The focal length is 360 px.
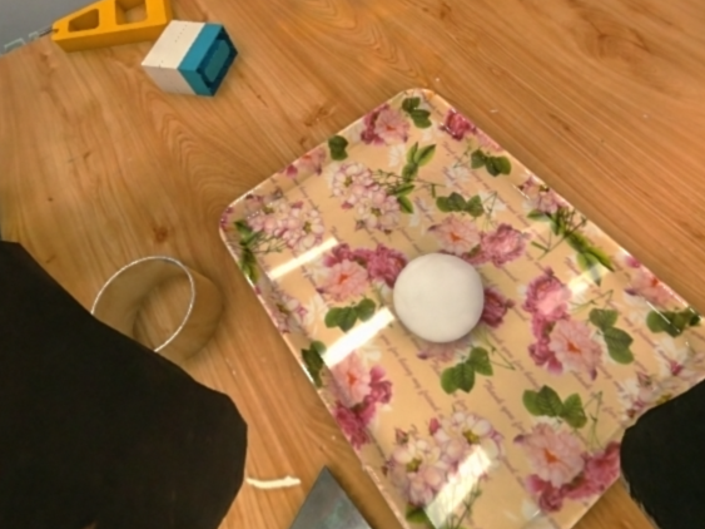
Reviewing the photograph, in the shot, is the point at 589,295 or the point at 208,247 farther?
the point at 208,247

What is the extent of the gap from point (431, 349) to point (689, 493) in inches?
7.27

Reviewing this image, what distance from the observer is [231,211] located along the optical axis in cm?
29.9

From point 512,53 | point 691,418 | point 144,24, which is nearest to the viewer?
point 691,418

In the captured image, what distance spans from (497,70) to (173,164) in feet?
1.030

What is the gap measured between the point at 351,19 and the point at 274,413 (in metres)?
0.387

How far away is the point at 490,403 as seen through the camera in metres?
0.223

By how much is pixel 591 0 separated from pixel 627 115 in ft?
0.506

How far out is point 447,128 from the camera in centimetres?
30.2

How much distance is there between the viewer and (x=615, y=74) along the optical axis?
29.3 centimetres

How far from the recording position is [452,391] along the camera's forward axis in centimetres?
23.0

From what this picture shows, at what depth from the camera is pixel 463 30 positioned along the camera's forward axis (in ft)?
1.136

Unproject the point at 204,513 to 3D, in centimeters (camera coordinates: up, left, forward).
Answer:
(-4.4, 2.5, 7.2)

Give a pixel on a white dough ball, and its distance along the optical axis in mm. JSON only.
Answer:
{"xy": [446, 300], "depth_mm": 222}

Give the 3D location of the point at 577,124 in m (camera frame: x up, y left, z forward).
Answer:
(0.121, -0.194, 0.283)

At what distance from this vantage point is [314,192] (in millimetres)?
305

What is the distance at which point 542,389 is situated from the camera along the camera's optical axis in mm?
219

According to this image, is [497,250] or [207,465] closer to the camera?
[207,465]

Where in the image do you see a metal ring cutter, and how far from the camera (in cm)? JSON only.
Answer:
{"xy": [135, 278], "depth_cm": 28.7}
